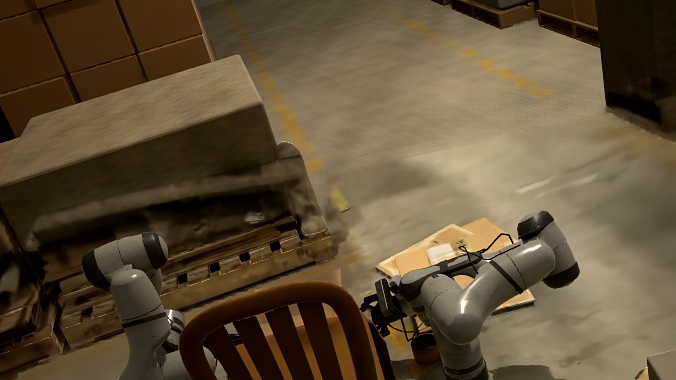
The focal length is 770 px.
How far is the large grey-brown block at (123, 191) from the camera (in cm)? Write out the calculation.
Actual size ≈ 102.9 cm
Opposite edges: (13, 228), (275, 141)
Apparent size = √((275 - 13)² + (228 - 141)²) = 276 px
Distance from the camera = focal length × actual size / apparent size = 770 × 102.9 / 276 = 287.1 cm
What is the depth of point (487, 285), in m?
1.956
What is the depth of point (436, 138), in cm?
404.8
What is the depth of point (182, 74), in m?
3.680
